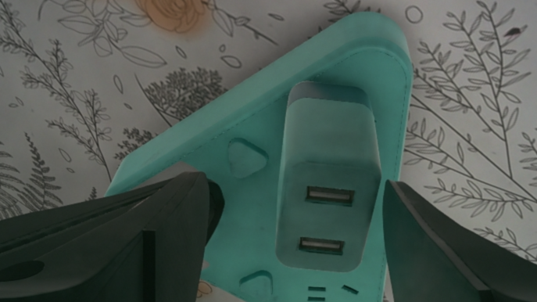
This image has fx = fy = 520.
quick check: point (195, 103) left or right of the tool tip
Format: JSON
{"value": "left"}
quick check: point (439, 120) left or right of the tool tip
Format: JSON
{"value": "right"}
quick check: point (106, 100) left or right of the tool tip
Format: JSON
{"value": "left"}
